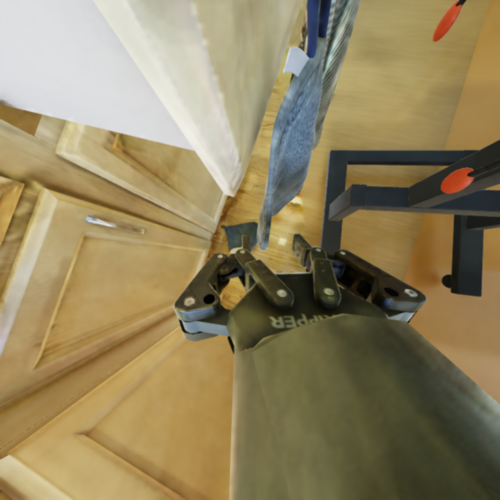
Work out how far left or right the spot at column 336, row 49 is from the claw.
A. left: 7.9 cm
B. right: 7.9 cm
B.
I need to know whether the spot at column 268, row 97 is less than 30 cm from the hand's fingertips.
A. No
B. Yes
B.
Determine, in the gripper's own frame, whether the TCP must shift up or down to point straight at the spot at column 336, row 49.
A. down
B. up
B.
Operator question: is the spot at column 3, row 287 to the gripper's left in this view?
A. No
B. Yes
B.
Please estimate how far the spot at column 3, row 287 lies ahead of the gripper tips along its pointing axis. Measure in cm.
0.6 cm
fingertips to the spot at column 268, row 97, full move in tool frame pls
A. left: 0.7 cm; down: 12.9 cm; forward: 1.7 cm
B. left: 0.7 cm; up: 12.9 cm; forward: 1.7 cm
B.
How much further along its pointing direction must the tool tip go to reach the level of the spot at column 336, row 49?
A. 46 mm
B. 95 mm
B.
